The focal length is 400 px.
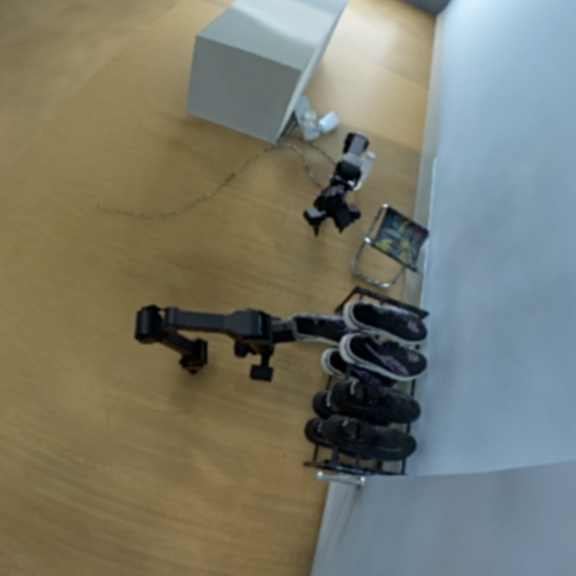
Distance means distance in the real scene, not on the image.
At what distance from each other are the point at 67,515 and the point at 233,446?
59.5cm

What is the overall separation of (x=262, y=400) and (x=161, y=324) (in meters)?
0.474

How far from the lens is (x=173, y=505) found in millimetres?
1061

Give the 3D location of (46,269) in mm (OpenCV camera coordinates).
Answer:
(-872, -66, 1261)

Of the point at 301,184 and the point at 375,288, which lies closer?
the point at 375,288

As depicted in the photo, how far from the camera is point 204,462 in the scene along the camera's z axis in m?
1.139

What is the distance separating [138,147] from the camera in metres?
1.554

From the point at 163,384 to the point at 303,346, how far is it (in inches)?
19.34

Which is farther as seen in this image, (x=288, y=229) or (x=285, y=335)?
(x=288, y=229)

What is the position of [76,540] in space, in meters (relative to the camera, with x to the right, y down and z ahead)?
(-0.690, 0.738, 0.938)

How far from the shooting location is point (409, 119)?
2.064 m

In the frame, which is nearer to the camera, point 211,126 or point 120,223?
point 120,223

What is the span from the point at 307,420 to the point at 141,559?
71.7 cm

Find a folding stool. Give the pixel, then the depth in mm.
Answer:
(405, 240), 1409 mm

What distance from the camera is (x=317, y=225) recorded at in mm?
1233

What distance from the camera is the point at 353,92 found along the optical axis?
2.037 meters

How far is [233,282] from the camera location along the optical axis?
1411 millimetres

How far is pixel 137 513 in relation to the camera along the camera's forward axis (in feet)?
3.359
